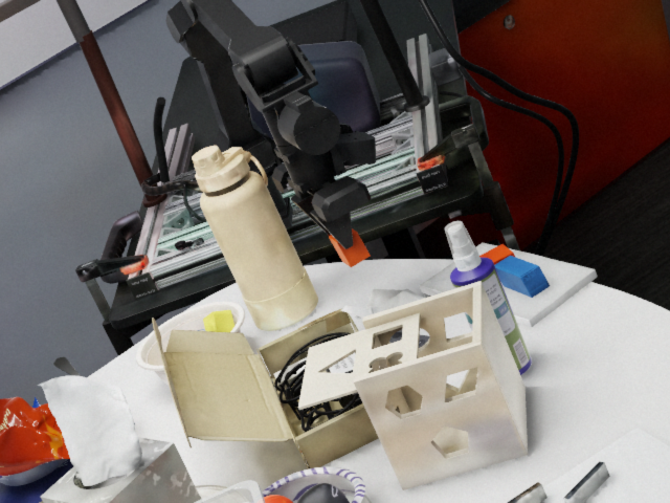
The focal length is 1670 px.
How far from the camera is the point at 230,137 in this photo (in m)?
2.337

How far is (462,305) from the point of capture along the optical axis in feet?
5.973

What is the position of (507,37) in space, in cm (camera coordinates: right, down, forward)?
(39.1, -48.6, 378.0)

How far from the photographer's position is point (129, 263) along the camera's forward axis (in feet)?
8.260

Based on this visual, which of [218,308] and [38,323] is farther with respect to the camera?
[38,323]

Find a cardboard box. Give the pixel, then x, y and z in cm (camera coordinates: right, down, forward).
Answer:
[207,377], at (-15.4, 15.3, 201.6)

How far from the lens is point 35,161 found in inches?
135.48

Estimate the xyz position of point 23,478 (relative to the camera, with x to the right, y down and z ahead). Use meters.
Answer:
(-0.376, 0.274, 2.016)

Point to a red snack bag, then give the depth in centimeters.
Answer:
(23, 447), 196.4 centimeters

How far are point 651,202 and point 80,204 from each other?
1.342 metres

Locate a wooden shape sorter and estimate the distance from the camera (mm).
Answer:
(438, 423), 1739 mm

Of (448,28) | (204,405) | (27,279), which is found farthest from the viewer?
(27,279)

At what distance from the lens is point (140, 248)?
2.590 meters

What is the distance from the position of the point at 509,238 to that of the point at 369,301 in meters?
0.400

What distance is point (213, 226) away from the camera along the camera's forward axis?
7.207ft

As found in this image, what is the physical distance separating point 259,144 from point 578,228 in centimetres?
173.6

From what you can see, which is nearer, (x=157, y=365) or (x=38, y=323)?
(x=157, y=365)

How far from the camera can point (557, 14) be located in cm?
385.9

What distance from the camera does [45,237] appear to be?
3.477 metres

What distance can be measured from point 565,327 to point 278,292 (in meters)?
0.438

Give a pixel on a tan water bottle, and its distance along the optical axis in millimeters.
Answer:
[254,261], 2198 millimeters
